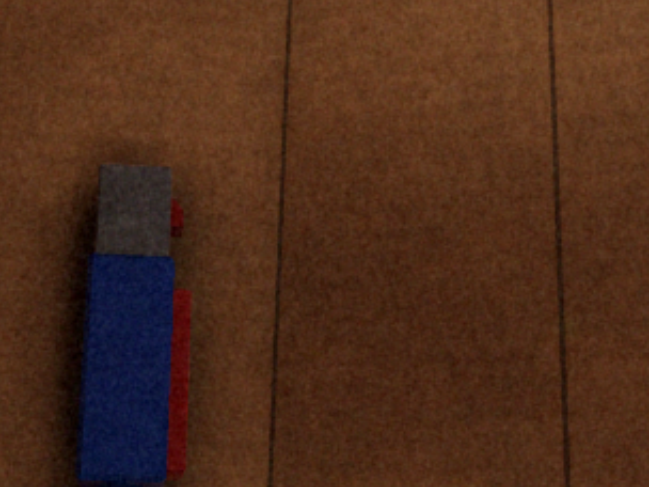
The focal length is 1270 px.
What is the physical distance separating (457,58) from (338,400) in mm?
72

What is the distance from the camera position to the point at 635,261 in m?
0.232

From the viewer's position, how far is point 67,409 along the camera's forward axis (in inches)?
9.25

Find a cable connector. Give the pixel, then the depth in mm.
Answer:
[118, 464], 219 mm

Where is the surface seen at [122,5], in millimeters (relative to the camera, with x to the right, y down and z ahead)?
(-42, -50, 263)

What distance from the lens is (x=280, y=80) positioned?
10.38 inches

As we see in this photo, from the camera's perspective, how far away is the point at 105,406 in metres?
0.222

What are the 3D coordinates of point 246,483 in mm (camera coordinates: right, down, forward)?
(-15, 45, 236)

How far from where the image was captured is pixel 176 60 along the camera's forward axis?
0.857 ft

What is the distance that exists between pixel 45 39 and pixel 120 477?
0.310ft

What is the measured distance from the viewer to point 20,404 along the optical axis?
0.234 meters

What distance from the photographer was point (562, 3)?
25.2 cm

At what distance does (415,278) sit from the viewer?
24.2 centimetres
